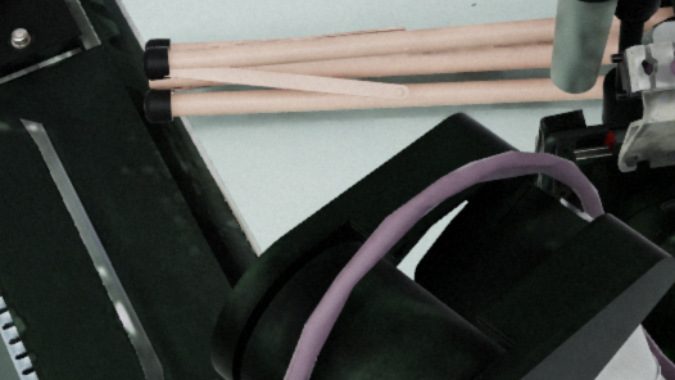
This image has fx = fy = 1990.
which nearer the point at [418, 363] or the black microphone stand located at [638, 1]	The point at [418, 363]
the point at [36, 263] vs the point at [634, 149] nearer	The point at [634, 149]
the point at [36, 263] ↔ the black microphone stand located at [638, 1] distance	39 centimetres
sensor-to-point at [72, 239] distance	114 centimetres
camera-to-point at [34, 60] distance	122 centimetres
